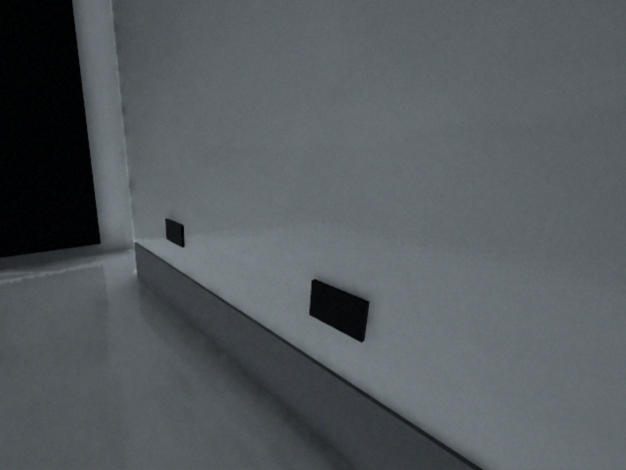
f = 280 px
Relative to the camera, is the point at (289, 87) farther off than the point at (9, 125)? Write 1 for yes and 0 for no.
0

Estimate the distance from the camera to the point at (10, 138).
12.7 cm

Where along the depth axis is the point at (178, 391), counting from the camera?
7.4 cm

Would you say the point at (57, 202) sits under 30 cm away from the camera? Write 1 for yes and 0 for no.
1

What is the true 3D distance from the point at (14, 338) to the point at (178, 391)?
6.3 cm

